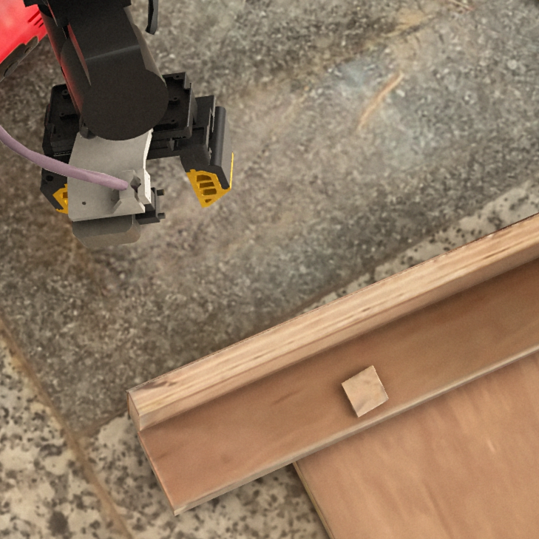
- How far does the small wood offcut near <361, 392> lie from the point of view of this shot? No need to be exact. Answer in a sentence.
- The small wood offcut near <361, 392> lies at roughly 1.8 m from the camera.
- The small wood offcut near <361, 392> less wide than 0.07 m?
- yes
